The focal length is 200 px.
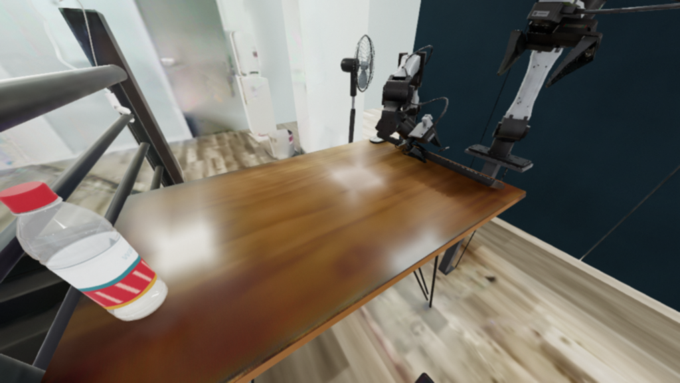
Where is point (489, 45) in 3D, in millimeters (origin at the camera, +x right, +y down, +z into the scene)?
(969, -948, 1297)

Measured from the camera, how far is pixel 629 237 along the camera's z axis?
41.41 inches

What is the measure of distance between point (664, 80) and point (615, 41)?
0.828 feet

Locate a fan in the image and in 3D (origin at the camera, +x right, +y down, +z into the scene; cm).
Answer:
[347, 62], at (6.6, -111.3, 172.7)

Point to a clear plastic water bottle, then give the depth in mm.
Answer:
[130,284], 277 mm

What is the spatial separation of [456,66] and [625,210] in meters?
1.283

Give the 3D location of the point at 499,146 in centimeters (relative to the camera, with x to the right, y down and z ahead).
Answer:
(59.0, -16.6, 73.9)

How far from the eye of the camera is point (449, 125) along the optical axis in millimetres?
1672

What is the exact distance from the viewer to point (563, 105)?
3.627ft

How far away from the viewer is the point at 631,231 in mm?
1040

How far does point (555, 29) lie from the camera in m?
0.385

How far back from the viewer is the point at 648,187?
958mm

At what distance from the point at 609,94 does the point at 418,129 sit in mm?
1183

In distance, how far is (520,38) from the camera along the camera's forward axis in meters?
0.434

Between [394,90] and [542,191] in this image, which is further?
[542,191]

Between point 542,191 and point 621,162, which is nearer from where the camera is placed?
point 621,162

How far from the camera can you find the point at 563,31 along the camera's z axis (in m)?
0.376

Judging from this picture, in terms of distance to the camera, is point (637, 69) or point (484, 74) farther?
point (484, 74)

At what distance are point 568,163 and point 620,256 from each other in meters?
0.565
